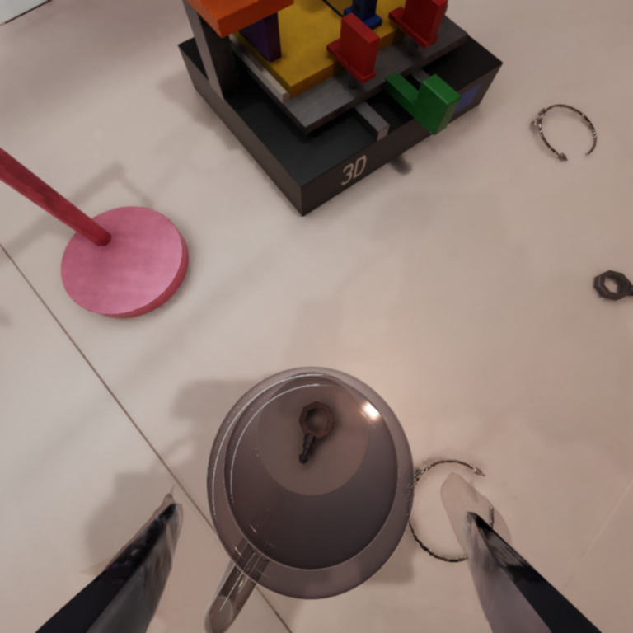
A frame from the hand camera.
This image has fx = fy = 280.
Given the open jewellery ring @ (560,156) and the earring stand @ (126,260), the farther one from the lens is the open jewellery ring.
Of the smoky glass mug @ (296,502) and the surface at (94,613), nearest the camera position is the surface at (94,613).
The depth of the toy printer @ (302,154) is 194 mm.
Between the surface at (64,452) and the surface at (49,260), the more distant from the lens is the surface at (49,260).
Relative to the camera, the surface at (167,185) sits at a depth of 227 mm.
Between the surface at (64,452) and the smoky glass mug @ (296,502), the distance is 178 mm.
Of the surface at (96,471) and the surface at (117,217), the one with the larger depth is the surface at (117,217).
The z-distance from the camera to the surface at (73,484) is 170 mm.
